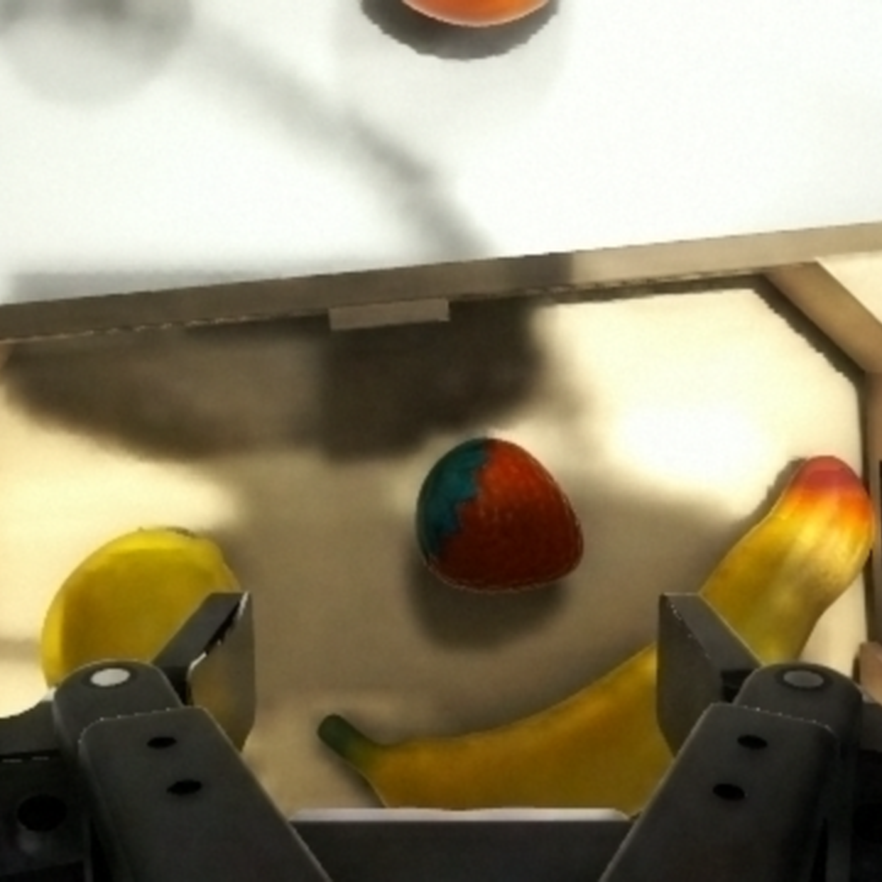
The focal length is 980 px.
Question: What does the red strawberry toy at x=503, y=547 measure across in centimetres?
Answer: 4.6 centimetres

